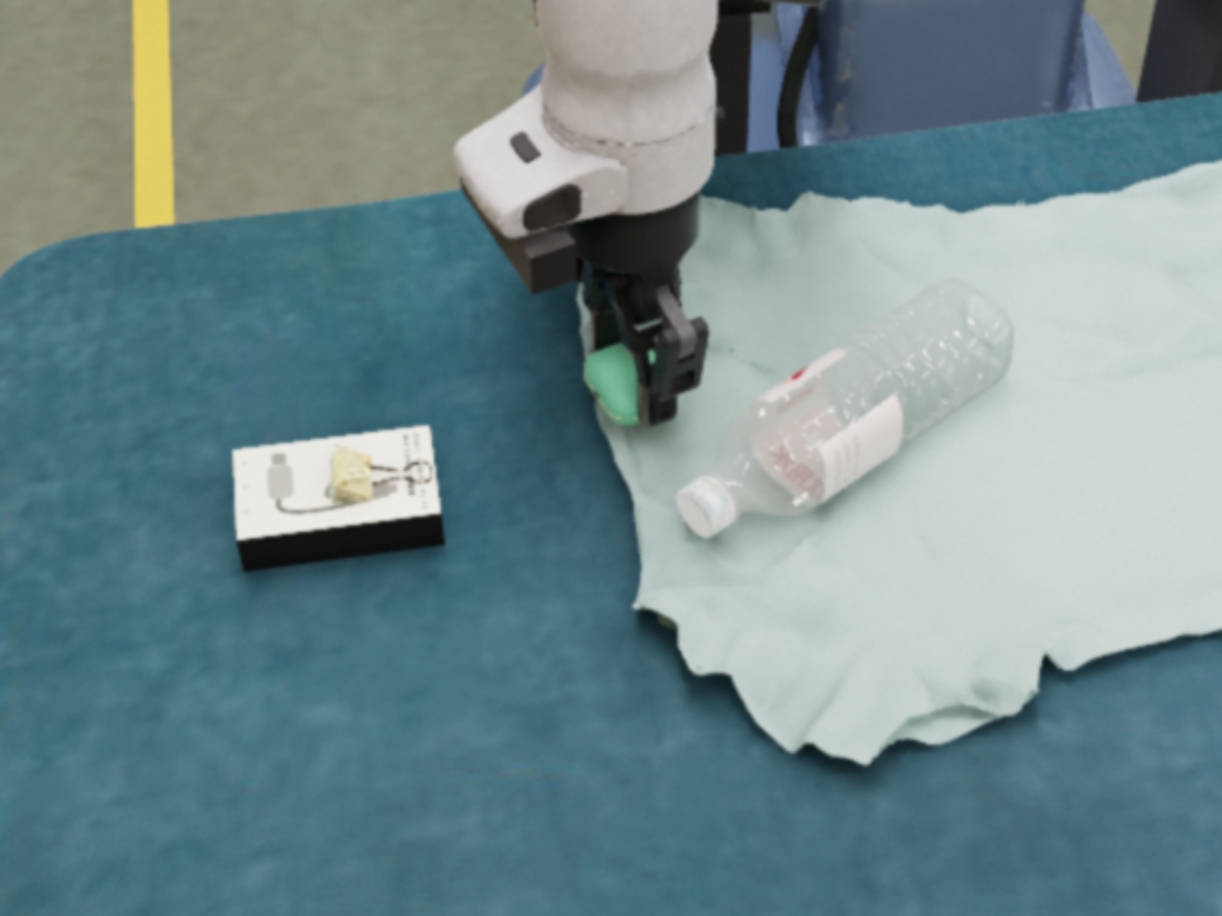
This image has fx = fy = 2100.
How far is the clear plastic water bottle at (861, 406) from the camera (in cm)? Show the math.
Physical size ~ 6.8 cm
Edges: (825, 354), (893, 453)
Size in the image = sqrt((893 - 825)**2 + (453 - 354)**2) = 120 px
Depth = focal length * physical size / size in the image = 2100 * 6.8 / 120 = 119.0 cm
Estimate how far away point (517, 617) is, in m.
1.136
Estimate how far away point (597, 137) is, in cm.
103.1
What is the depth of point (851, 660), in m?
1.104
